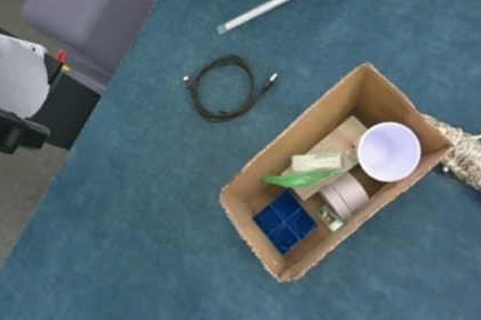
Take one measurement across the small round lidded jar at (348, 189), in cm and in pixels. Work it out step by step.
Physical size ≈ 4.9 cm
Endpoints: (339, 177), (361, 206)
Size in pixels = √((361 − 339)² + (206 − 177)²) = 36 px
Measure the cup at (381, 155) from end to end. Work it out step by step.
Physical size ≈ 7.0 cm
Endpoints: (361, 165), (416, 138)
Size in pixels = √((416 − 361)² + (165 − 138)²) = 61 px
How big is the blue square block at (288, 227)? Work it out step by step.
Physical size ≈ 6.6 cm
Endpoints: (268, 203), (300, 241)
Size in pixels = √((300 − 268)² + (241 − 203)²) = 50 px
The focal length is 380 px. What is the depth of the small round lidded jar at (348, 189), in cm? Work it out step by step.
Depth = focal length × physical size / size in pixels = 380 × 4.9 / 36 = 51.7 cm
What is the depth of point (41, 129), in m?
0.328
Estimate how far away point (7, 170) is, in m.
1.622
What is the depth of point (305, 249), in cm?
55.8
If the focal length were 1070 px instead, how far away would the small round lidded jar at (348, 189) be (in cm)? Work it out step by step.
Depth = focal length × physical size / size in pixels = 1070 × 4.9 / 36 = 145.6 cm
